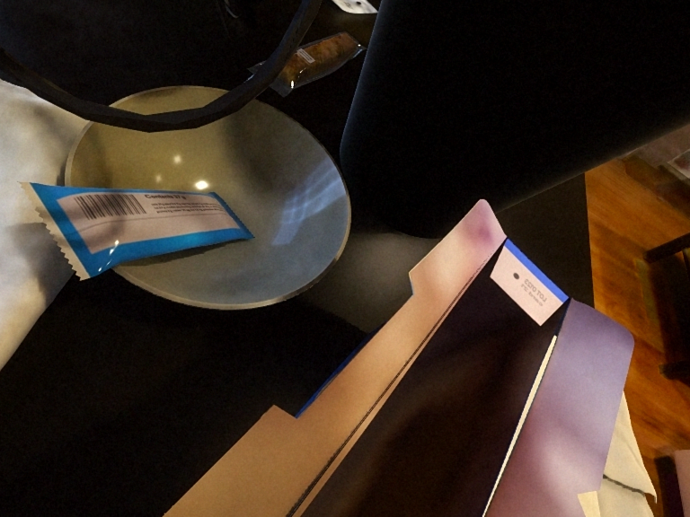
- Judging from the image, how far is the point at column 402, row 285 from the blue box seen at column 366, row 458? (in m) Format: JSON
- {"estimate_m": 0.152}
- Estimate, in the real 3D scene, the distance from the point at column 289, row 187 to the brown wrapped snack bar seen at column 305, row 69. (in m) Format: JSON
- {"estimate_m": 0.168}
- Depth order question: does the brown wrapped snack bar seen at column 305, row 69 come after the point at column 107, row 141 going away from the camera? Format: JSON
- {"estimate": true}
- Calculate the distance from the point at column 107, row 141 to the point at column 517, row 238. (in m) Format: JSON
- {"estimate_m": 0.399}
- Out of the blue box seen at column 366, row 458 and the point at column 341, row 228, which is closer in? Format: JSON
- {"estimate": "blue box seen at column 366, row 458"}
